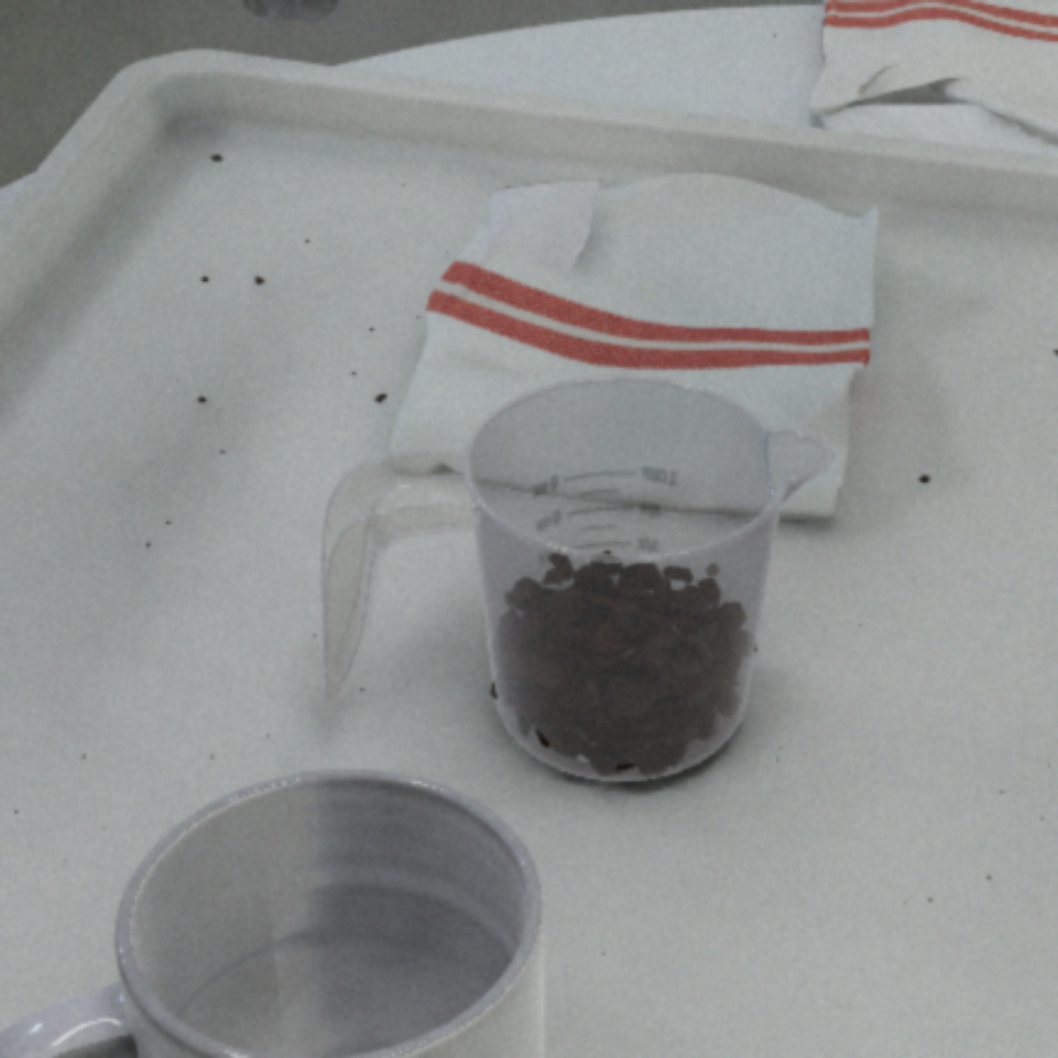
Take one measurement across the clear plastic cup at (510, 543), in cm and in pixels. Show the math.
Real span: about 11.4 cm
Edge pixels: (333, 493), (761, 616)
Apparent span = sqrt((761 - 333)^2 + (616 - 493)^2) = 445 px
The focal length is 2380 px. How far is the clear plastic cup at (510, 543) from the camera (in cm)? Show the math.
Distance from the camera = focal length * real span / apparent span = 2380 * 11.4 / 445 = 61.0 cm
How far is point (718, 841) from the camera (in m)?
0.623
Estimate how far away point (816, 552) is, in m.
0.728
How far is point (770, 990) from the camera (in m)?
0.583
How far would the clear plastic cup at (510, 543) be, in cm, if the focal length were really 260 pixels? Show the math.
Distance from the camera = focal length * real span / apparent span = 260 * 11.4 / 445 = 6.7 cm
